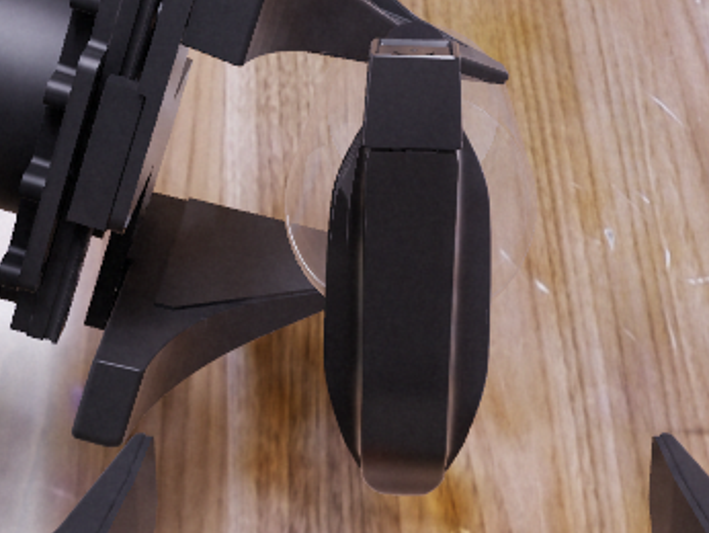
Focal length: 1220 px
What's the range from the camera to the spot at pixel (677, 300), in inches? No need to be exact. 18in
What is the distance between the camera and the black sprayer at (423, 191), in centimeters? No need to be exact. 19cm
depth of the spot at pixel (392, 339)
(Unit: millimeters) 203mm
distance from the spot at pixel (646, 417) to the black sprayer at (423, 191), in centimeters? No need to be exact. 27cm
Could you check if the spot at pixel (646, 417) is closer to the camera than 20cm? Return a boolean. false
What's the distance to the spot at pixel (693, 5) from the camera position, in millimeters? 504mm
